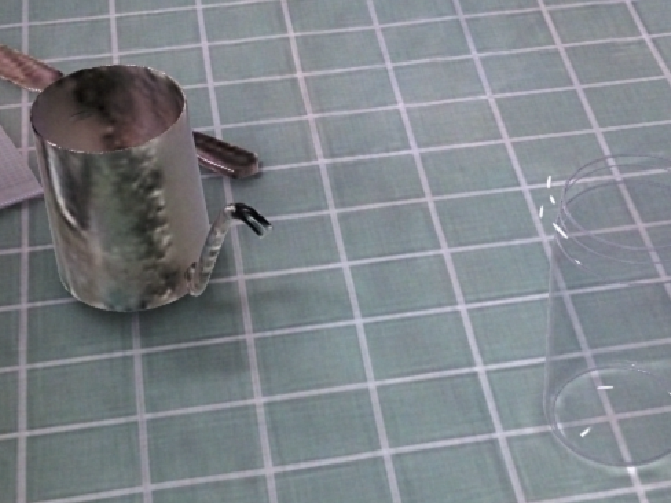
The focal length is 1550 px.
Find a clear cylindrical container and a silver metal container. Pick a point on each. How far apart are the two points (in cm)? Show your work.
Clear cylindrical container: at (646, 378), depth ≈ 57.4 cm
Silver metal container: at (109, 187), depth ≈ 63.3 cm
Gap across the image ≈ 22.5 cm
Depth gap = 63.3 − 57.4 = 5.9 cm
Distance = √(gap across the image² + depth gap²) = √(22.5² + 5.9²) = 23.3 cm
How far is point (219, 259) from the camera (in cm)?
70.5
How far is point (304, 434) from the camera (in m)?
0.625
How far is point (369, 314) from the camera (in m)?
0.678
